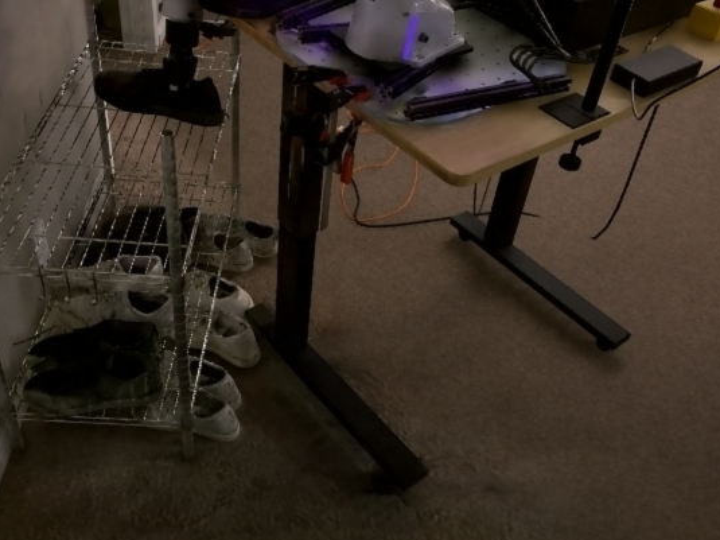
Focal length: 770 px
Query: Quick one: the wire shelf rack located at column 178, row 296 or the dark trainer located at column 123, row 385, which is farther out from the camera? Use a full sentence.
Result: Of the dark trainer located at column 123, row 385 and the wire shelf rack located at column 178, row 296, the one with the larger depth is the dark trainer.
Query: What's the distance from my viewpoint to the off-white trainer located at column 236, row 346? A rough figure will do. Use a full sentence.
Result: From the look of it, the off-white trainer located at column 236, row 346 is 7ft from the camera.
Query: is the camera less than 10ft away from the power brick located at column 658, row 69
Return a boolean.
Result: true
